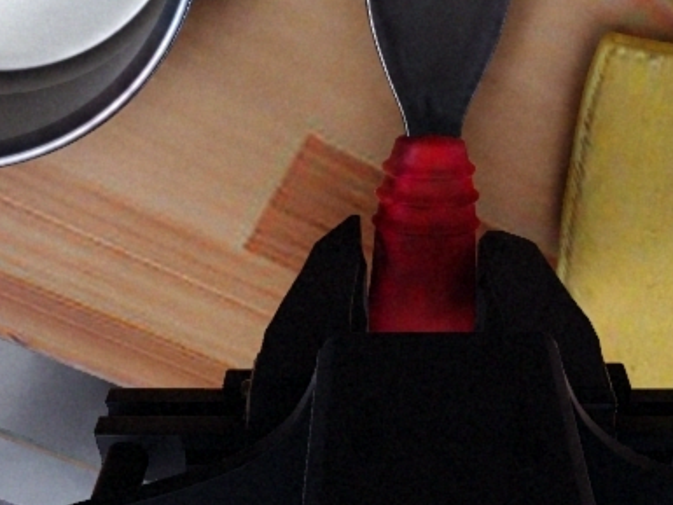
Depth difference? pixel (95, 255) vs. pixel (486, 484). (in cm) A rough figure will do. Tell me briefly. By about 12 centimeters.
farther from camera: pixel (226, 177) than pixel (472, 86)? Yes.
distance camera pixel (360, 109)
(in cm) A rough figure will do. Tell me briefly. Around 18 centimeters.
